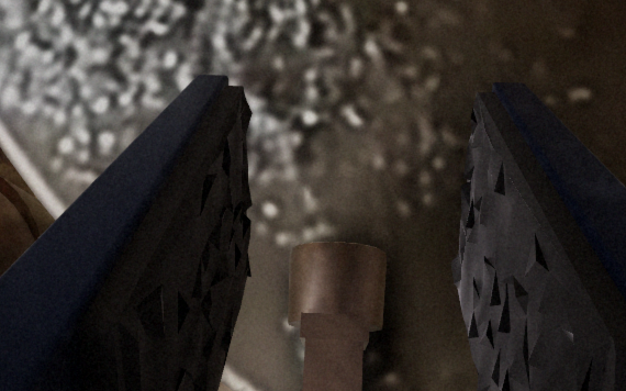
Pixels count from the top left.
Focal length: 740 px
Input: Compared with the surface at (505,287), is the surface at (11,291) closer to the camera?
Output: Yes
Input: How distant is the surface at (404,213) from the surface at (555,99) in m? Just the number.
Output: 0.031
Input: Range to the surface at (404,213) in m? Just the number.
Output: 0.115
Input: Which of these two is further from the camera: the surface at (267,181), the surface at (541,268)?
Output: surface at (267,181)
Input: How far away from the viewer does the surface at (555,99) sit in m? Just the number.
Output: 0.120
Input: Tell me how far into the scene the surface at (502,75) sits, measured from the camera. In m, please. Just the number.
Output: 0.121
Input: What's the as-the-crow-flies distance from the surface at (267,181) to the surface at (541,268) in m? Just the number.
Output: 0.069
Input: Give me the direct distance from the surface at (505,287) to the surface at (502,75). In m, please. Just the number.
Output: 0.064
